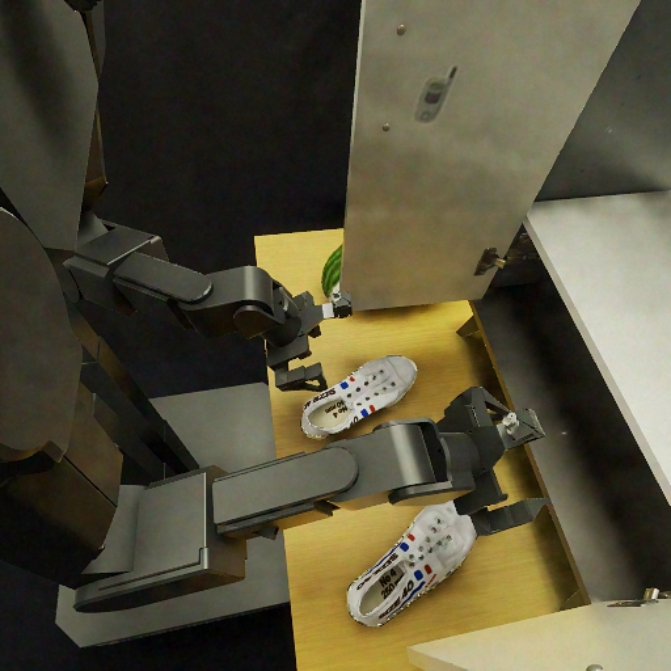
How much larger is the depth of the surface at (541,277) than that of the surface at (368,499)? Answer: 40.6 centimeters
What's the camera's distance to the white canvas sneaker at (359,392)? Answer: 82.2 centimeters
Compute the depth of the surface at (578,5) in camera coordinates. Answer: 41.6 centimeters
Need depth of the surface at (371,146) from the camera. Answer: 51.2 centimeters
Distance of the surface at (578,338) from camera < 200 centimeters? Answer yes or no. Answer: yes
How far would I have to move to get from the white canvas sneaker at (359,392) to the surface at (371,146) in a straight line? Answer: 44.5 centimeters
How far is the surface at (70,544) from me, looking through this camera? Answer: 34.3 centimeters
